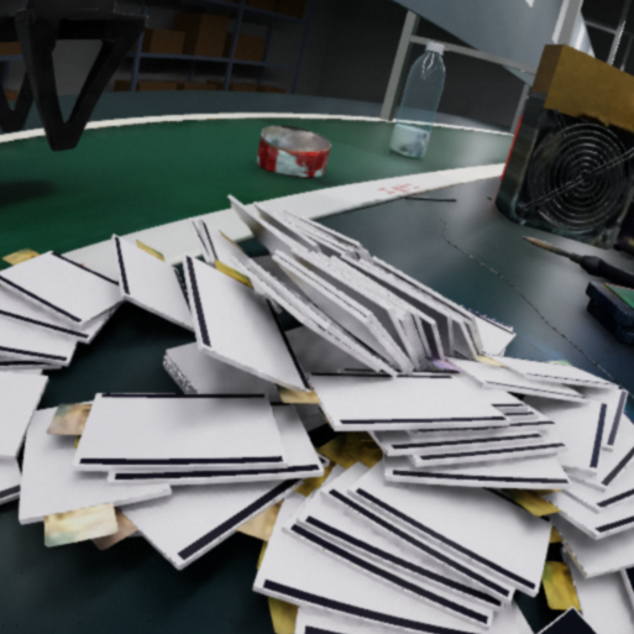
1. How far does the spot at pixel (x=597, y=455) lie from the point of view of this shot (mm)?
Looks like 161 millimetres.
2. How far does the spot at pixel (x=274, y=430) lie from the point of view of this shot (mm)?
Looks like 155 millimetres.
3. How far does the fume fan at (x=602, y=166) lie from the point of view of this shot (mm)?
Looks like 519 millimetres.
